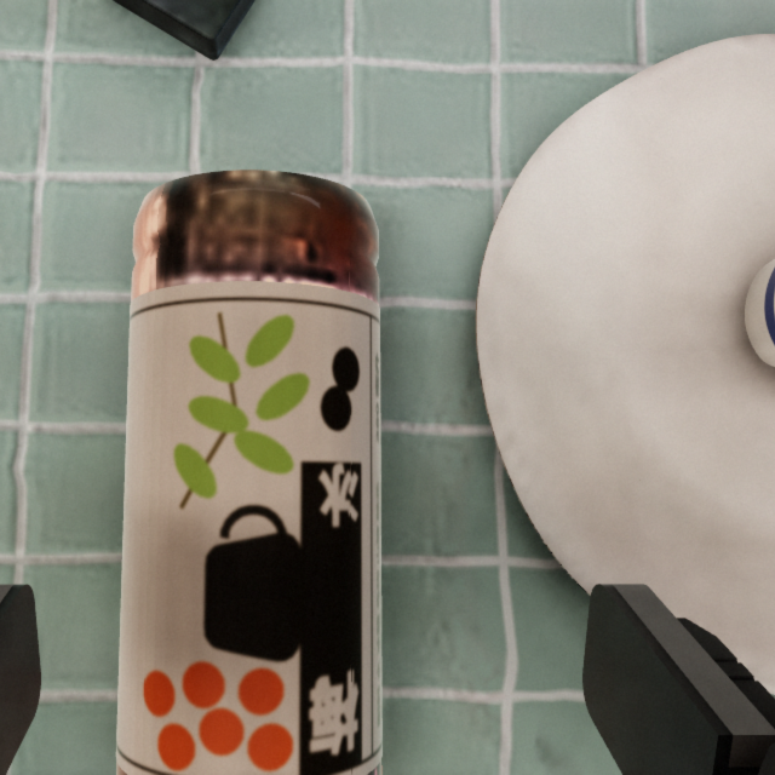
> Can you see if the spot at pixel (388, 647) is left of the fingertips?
No
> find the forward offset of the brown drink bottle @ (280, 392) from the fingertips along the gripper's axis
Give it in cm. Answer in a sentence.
Ignoring sideways offset, the brown drink bottle @ (280, 392) is ahead of the fingertips along the approach axis by 4.9 cm.
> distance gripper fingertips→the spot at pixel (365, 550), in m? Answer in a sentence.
From the end effector fingertips to the spot at pixel (365, 550) it is 0.053 m.
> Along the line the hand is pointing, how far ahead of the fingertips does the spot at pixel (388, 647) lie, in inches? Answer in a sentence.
To be level with the spot at pixel (388, 647), the gripper must still advance 3.4 in.
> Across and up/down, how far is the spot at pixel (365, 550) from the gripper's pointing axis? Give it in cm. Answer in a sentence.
The sideways and vertical offset from the gripper's axis to the spot at pixel (365, 550) is 1.3 cm right and 1.2 cm down.
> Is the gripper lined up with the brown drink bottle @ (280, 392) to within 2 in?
Yes
